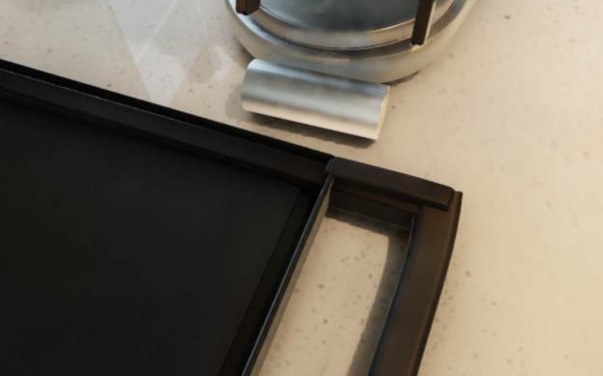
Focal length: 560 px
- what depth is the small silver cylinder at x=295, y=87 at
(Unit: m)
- About 0.310 metres
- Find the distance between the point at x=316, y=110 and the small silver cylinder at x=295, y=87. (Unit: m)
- About 0.017 metres
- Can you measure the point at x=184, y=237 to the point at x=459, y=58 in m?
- About 0.203 metres
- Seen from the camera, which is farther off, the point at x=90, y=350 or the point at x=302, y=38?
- The point at x=302, y=38
